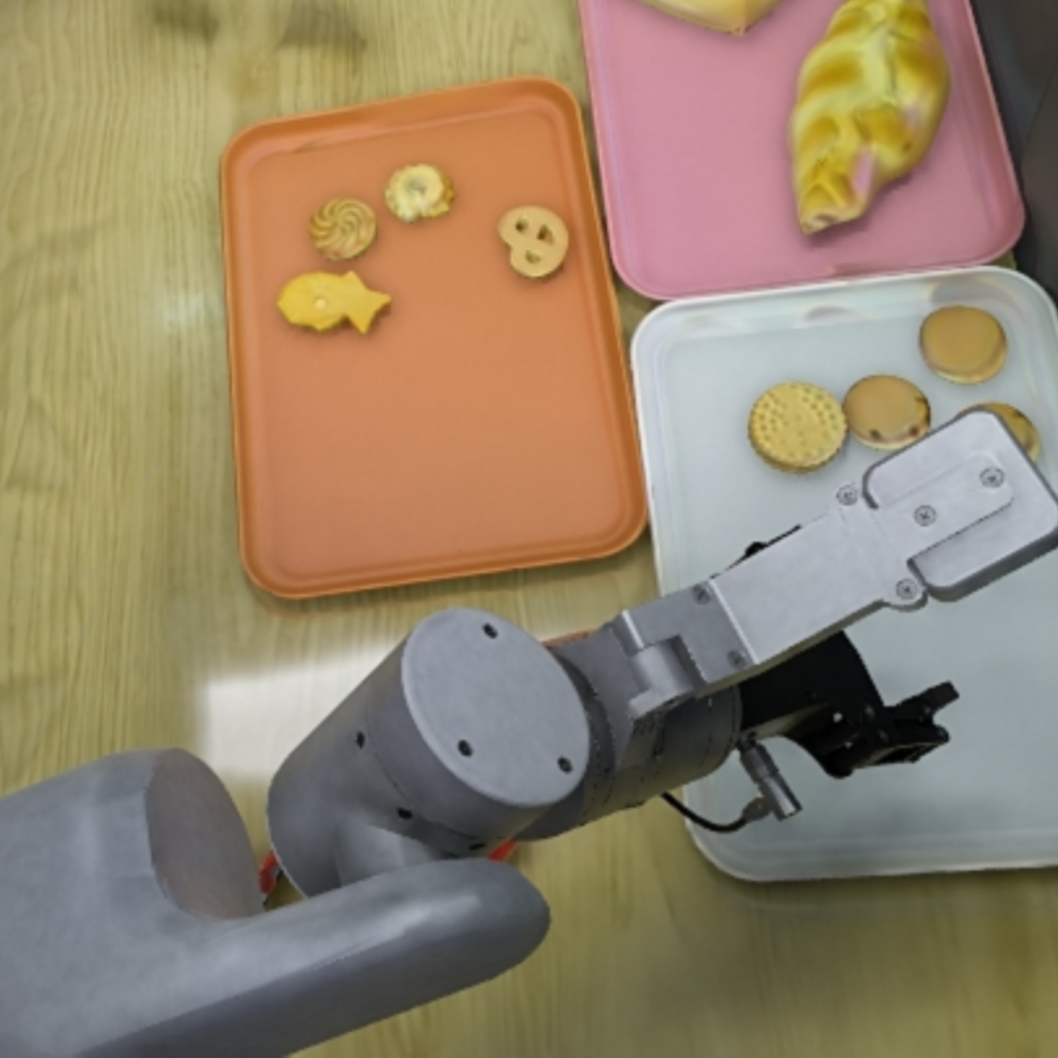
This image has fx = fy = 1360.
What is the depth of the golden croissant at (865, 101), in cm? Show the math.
True size ≈ 8.3 cm
Opposite edges: (800, 69), (935, 136)
Size in pixels = √((935 - 800)² + (136 - 69)²) = 151 px
Depth = focal length × true size / size in pixels = 1360 × 8.3 / 151 = 74.8 cm
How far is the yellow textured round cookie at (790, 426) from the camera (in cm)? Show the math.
True size ≈ 4.8 cm
Opposite edges: (747, 417), (843, 437)
Size in pixels = √((843 - 747)² + (437 - 417)²) = 98 px
Depth = focal length × true size / size in pixels = 1360 × 4.8 / 98 = 66.6 cm
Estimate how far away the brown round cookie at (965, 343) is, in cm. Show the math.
True size ≈ 4.4 cm
Opposite edges: (917, 343), (1007, 343)
Size in pixels = 1007 - 917 = 90 px
Depth = focal length × true size / size in pixels = 1360 × 4.4 / 90 = 66.5 cm
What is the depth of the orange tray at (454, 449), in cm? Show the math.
True size ≈ 21.9 cm
Opposite edges: (227, 362), (620, 308)
Size in pixels = √((620 - 227)² + (362 - 308)²) = 397 px
Depth = focal length × true size / size in pixels = 1360 × 21.9 / 397 = 75.0 cm
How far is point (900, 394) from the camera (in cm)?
69.9
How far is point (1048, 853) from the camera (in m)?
0.61
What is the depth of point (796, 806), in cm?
45.4
